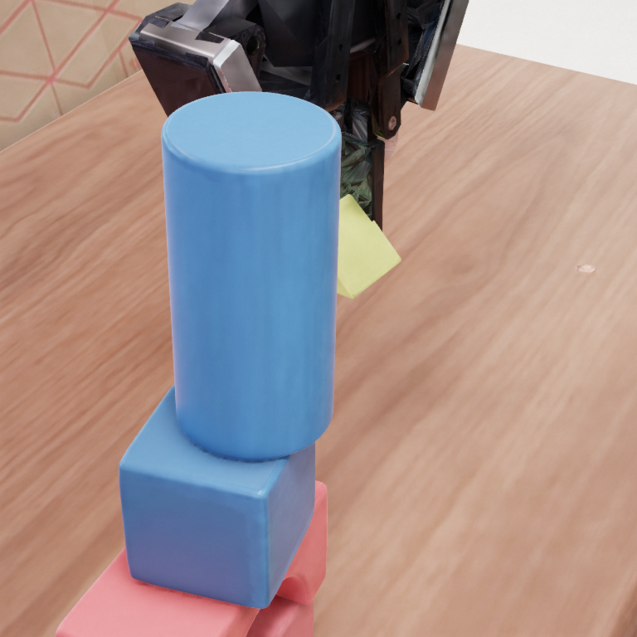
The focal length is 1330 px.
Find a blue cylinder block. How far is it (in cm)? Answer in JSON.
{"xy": [245, 274], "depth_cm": 22.1}
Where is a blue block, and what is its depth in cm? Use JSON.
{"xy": [179, 512], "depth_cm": 24.5}
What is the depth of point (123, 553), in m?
0.27
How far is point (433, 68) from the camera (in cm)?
42.9
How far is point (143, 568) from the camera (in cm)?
25.6
